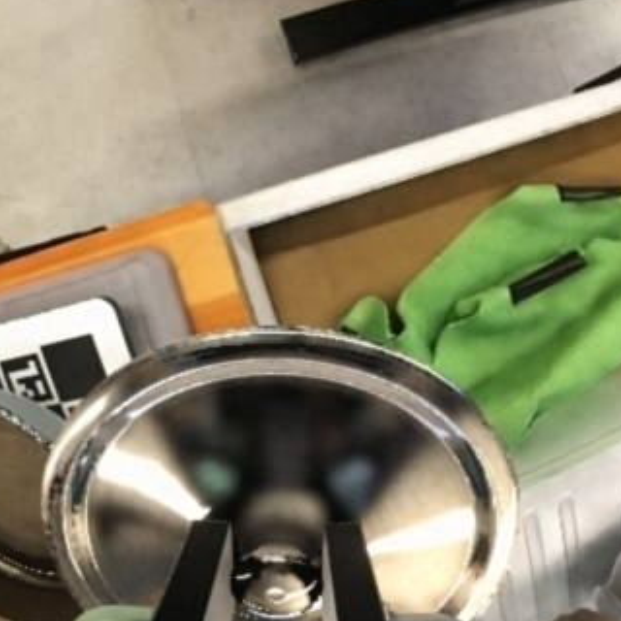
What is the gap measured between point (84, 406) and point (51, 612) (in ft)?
0.419

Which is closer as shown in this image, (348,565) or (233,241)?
(348,565)

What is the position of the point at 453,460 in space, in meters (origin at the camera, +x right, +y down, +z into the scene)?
(0.028, 0.030, 0.099)

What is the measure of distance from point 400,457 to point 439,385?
16mm

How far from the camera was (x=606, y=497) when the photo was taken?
0.720 ft

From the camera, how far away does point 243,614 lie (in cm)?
10.2

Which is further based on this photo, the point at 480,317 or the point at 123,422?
the point at 480,317

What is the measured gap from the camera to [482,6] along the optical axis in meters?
0.669

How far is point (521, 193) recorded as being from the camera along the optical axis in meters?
0.264

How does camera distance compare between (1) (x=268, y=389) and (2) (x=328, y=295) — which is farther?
(2) (x=328, y=295)

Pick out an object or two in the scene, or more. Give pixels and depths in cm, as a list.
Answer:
- green cloth (499, 294): 26.0 cm

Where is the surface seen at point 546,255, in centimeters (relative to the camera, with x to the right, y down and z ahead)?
(13.5, -2.7, 28.2)

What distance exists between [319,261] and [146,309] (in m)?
0.114

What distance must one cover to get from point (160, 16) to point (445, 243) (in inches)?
26.33

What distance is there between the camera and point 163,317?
0.193m

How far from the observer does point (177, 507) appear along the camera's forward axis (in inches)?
3.83

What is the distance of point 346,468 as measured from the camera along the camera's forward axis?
97 mm

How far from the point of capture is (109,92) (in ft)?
2.363
